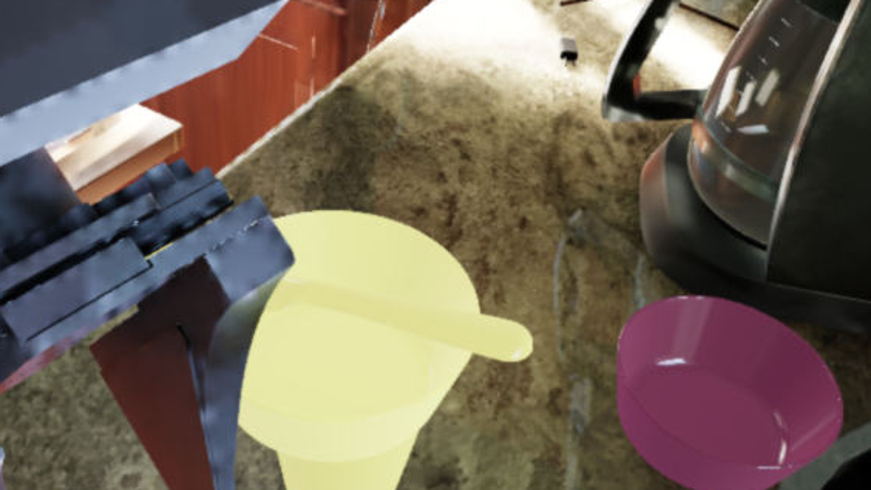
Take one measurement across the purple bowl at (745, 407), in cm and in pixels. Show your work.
Real span ≈ 12.1 cm
Edges: (618, 395), (841, 395)
Apparent span = 841 - 618 = 223 px
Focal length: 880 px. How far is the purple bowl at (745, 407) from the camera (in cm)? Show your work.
Distance from the camera = focal length · real span / apparent span = 880 · 12.1 / 223 = 47.7 cm
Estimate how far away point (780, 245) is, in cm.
53.8
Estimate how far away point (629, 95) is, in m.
0.62
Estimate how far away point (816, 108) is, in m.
0.47
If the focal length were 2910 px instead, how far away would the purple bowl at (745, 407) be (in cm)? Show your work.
Distance from the camera = focal length · real span / apparent span = 2910 · 12.1 / 223 = 157.9 cm
